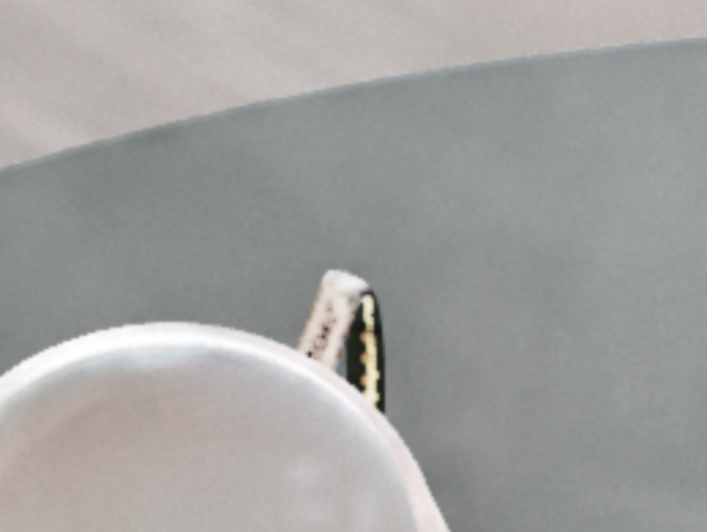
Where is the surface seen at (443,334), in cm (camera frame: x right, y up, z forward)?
(1.6, -1.2, 82.2)

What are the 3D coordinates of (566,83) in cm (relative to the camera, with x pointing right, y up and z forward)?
(4.0, 3.4, 84.8)

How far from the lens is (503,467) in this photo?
2.647 feet

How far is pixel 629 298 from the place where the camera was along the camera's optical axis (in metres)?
0.823

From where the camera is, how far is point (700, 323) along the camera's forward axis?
2.687 feet

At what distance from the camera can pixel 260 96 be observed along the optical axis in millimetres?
1744

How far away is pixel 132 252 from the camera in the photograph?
32.91 inches

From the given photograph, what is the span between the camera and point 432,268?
829 mm

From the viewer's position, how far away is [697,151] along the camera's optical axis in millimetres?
838

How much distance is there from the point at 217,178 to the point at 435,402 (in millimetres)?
63

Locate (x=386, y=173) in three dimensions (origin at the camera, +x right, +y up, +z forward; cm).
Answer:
(0.6, 1.7, 84.1)

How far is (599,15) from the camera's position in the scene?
1753mm

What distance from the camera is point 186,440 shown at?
75.2 centimetres
